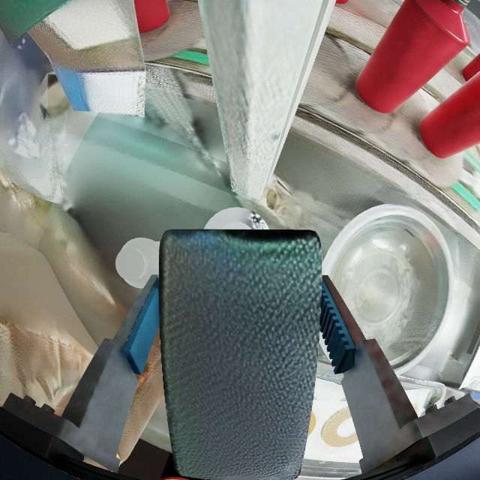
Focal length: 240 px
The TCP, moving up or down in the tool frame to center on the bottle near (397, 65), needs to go 6.8 inches up.
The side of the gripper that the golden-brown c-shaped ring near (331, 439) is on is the right.
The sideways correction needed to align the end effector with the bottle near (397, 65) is 6.8 inches to the right.
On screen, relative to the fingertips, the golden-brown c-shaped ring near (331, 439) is lower.
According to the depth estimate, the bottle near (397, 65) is 6.9 inches from the camera.
